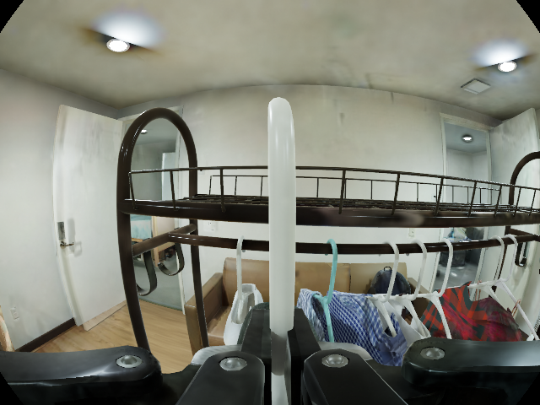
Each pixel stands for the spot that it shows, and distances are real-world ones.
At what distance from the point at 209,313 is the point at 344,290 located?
3.858 ft

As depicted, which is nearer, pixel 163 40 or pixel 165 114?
pixel 165 114

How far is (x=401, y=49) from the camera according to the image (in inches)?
43.18

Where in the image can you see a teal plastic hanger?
[328, 299]

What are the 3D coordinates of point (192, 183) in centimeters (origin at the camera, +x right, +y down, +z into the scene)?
(-15.8, -3.9, 42.8)

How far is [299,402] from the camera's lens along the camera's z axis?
37mm

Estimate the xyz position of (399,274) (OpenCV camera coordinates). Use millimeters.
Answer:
(1119, 623, 1600)

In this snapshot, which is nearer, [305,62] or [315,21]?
[315,21]

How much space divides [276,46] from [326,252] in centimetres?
156.3

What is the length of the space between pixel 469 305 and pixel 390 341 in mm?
271

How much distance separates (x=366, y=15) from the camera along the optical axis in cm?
85.6

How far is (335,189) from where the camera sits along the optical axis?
1971 mm

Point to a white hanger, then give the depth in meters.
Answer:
(285,202), 0.052 meters

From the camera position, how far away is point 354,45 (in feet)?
3.92

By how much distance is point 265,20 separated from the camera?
3.328 feet

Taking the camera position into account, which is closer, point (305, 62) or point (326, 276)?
point (305, 62)

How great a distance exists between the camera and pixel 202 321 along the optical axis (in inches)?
18.26

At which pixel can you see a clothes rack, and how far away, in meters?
(197, 205), 0.212 meters

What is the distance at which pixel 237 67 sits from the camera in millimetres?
1611

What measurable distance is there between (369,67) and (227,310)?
2.43 m
